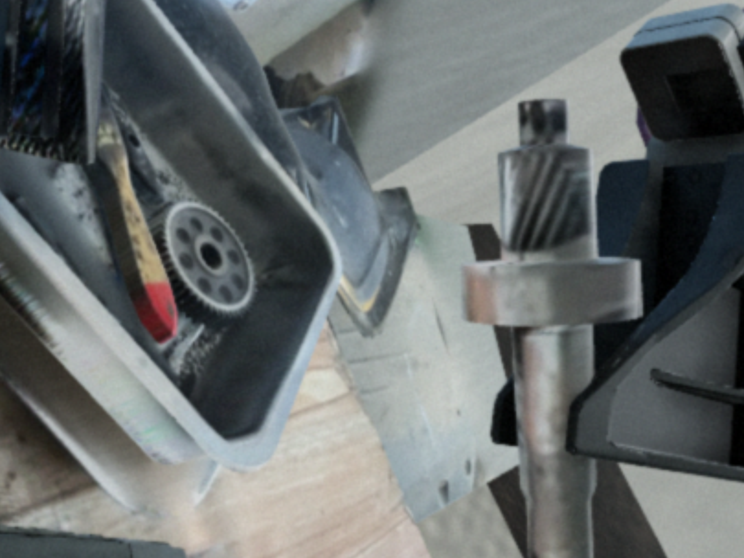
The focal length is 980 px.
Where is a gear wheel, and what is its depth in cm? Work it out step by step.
Pixel: (195, 261)
Edge pixels: (183, 198), (229, 326)
Size in the image = √((229 - 183)² + (326 - 198)²) = 136 px
Real size ≈ 7.3 cm
Distance from the camera = focal length · real size / size in the image = 980 · 7.3 / 136 = 52.6 cm
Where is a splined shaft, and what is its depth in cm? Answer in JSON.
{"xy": [575, 289], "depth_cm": 23.8}
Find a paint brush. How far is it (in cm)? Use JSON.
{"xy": [160, 309], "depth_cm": 45.5}
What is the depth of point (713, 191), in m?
0.33
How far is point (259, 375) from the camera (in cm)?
46.2
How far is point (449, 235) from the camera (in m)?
1.34
